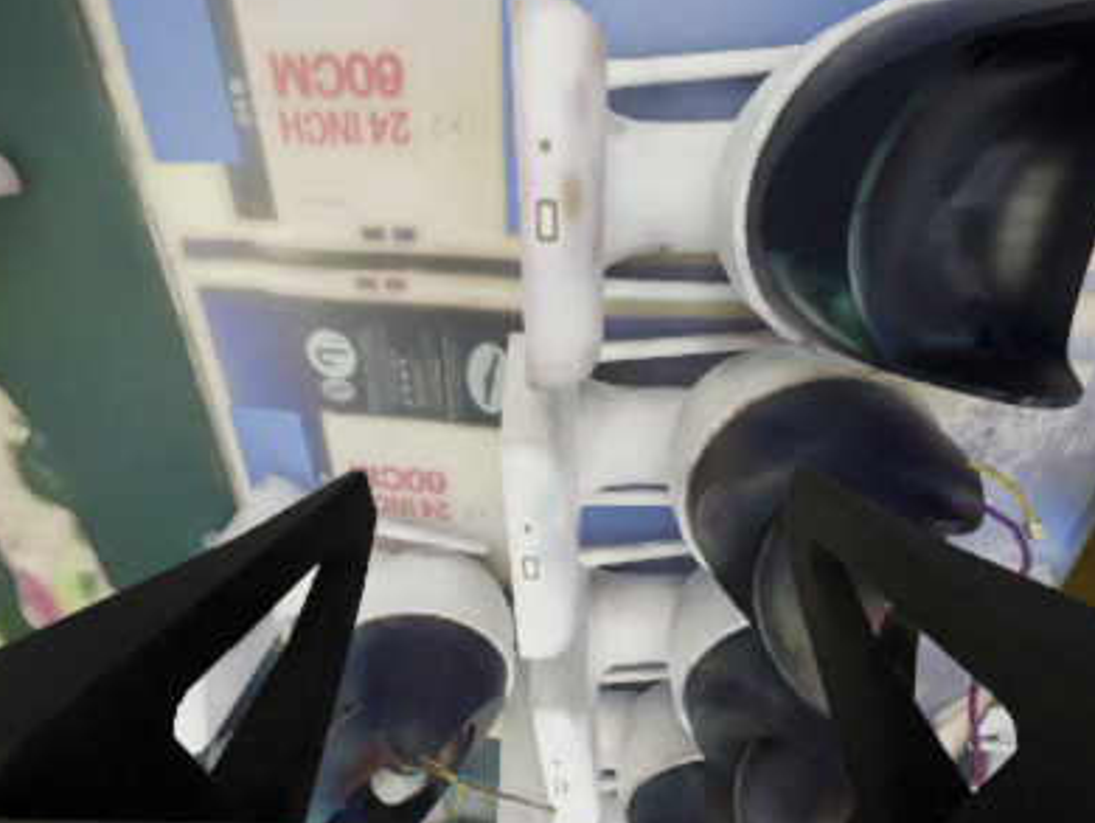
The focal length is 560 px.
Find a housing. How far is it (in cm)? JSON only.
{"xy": [939, 214], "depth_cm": 17.4}
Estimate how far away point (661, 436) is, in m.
0.28
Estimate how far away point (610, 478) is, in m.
0.29
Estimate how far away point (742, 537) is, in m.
0.22
